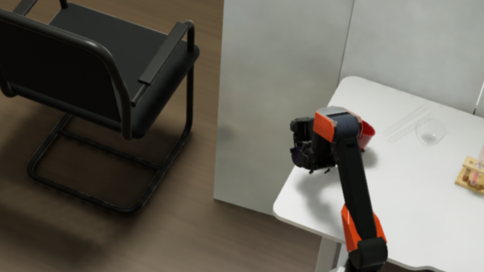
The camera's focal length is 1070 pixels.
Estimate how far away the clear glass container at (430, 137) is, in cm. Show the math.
Real span: about 8.9 cm
Opposite edges: (417, 138), (443, 122)
Span in the image = sqrt((443 - 417)^2 + (138 - 122)^2) = 31 px
Distance from the camera = focal length * real span / span in the image = 1070 * 8.9 / 31 = 307.2 cm
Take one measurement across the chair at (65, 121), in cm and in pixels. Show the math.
Real span: about 65.0 cm
Opposite edges: (44, 185), (102, 12)
Span in the image = sqrt((102 - 44)^2 + (185 - 12)^2) = 182 px
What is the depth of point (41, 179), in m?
3.862
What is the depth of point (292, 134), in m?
3.442
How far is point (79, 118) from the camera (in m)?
4.082
